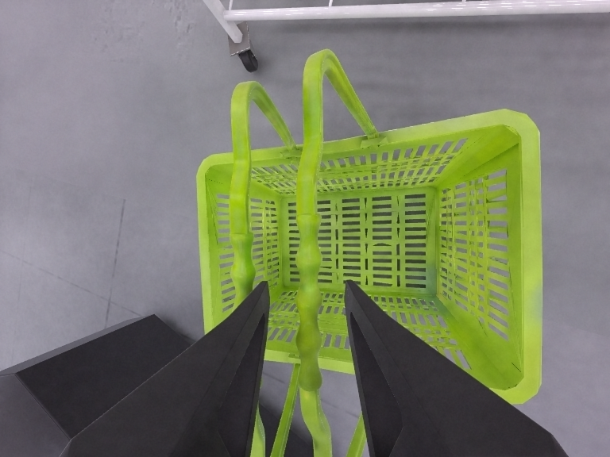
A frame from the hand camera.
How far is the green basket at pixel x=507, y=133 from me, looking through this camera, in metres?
about 0.198 metres
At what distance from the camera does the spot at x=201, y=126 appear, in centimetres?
about 50.1 centimetres
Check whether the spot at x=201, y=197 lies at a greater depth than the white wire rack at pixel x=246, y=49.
no
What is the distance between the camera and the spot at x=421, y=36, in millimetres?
about 372 millimetres
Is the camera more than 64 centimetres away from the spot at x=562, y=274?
no
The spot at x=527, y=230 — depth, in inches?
about 7.5 inches
